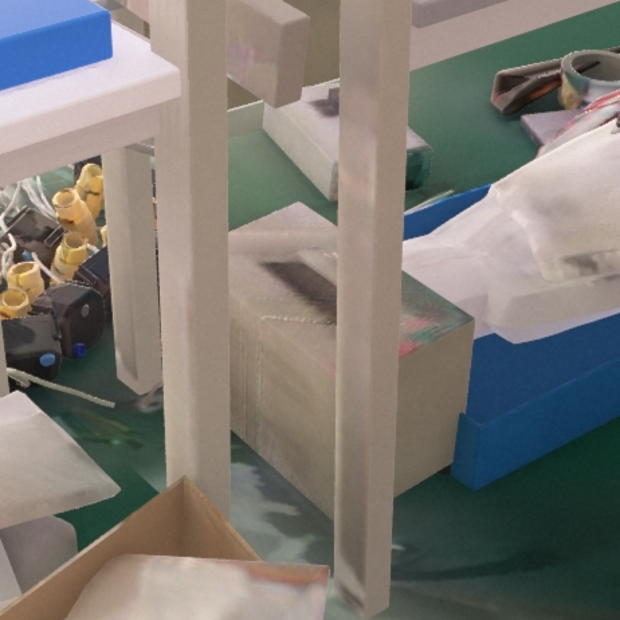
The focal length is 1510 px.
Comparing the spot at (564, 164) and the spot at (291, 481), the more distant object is the spot at (564, 164).
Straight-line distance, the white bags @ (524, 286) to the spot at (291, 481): 0.9 feet.
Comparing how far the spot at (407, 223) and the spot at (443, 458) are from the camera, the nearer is the spot at (443, 458).
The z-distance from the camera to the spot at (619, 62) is 6.2 feet.
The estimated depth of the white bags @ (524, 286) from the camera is 4.4 feet.
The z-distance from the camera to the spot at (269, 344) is 4.0 feet.
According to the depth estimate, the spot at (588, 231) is 4.6 feet from the camera.
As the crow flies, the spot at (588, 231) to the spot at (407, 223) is 0.7 feet.
